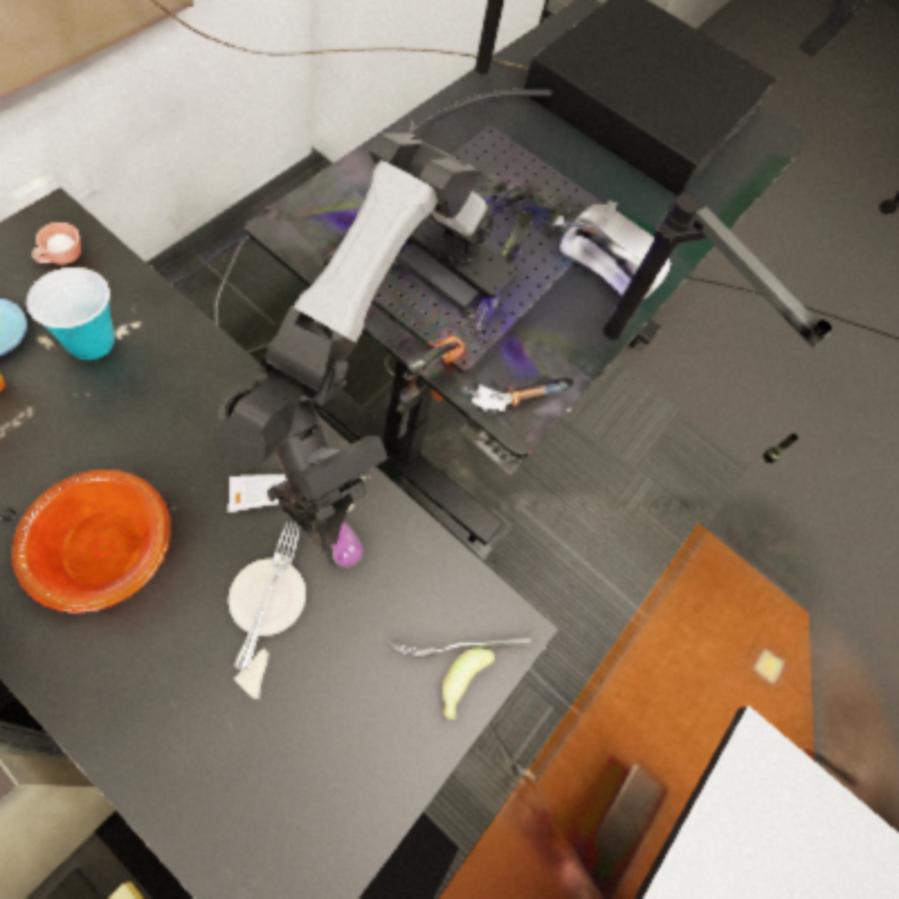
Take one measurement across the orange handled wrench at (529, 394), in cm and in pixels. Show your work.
Physical size ≈ 14.3 cm
Opposite edges: (472, 400), (561, 392)
Size in the image = √((561 − 472)² + (400 − 392)²) = 89 px
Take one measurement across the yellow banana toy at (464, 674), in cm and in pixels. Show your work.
Physical size ≈ 7.9 cm
Opposite edges: (445, 705), (481, 649)
Size in the image = √((481 − 445)² + (705 − 649)²) = 67 px
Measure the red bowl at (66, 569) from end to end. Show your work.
Physical size ≈ 17.7 cm
Opposite edges: (43, 492), (139, 588)
Size in the image = √((139 − 43)² + (588 − 492)²) = 136 px
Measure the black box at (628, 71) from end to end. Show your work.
Physical size ≈ 38.5 cm
Opposite edges: (569, 31), (730, 139)
Size in the image = √((730 − 569)² + (139 − 31)²) = 194 px
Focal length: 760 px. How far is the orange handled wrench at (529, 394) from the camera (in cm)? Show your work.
Distance = focal length × physical size / size in the image = 760 × 14.3 / 89 = 122.1 cm
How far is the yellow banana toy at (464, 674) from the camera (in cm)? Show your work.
Distance = focal length × physical size / size in the image = 760 × 7.9 / 67 = 89.6 cm
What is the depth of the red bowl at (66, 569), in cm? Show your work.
Distance = focal length × physical size / size in the image = 760 × 17.7 / 136 = 98.9 cm
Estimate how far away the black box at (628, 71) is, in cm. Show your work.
Distance = focal length × physical size / size in the image = 760 × 38.5 / 194 = 150.8 cm
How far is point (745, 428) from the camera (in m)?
2.116
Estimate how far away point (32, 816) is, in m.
1.034
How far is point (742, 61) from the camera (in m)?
1.549
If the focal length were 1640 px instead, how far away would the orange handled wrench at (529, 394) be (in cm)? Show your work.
Distance = focal length × physical size / size in the image = 1640 × 14.3 / 89 = 263.5 cm
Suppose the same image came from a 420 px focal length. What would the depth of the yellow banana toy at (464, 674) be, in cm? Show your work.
Distance = focal length × physical size / size in the image = 420 × 7.9 / 67 = 49.5 cm
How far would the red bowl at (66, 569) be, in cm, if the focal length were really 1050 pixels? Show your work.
Distance = focal length × physical size / size in the image = 1050 × 17.7 / 136 = 136.7 cm
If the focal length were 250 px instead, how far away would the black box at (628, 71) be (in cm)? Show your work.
Distance = focal length × physical size / size in the image = 250 × 38.5 / 194 = 49.6 cm
